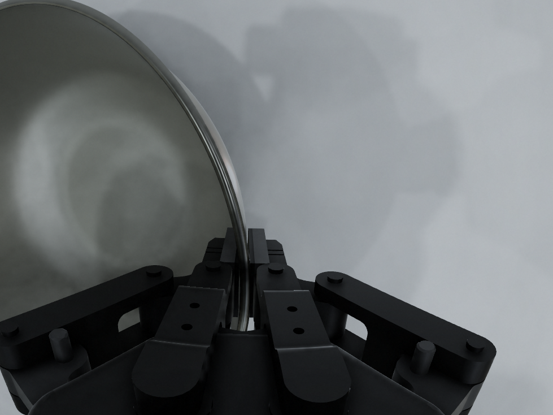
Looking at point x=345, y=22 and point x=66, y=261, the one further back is point x=66, y=261.
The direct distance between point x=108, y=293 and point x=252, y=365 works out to 1.8 inches.
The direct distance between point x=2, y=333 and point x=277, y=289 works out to 2.9 inches.
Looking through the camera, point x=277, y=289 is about 4.2 inches away.
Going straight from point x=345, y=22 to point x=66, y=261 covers 9.6 inches.
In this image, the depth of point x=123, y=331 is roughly 4.3 inches.
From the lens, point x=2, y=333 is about 2.7 inches away.
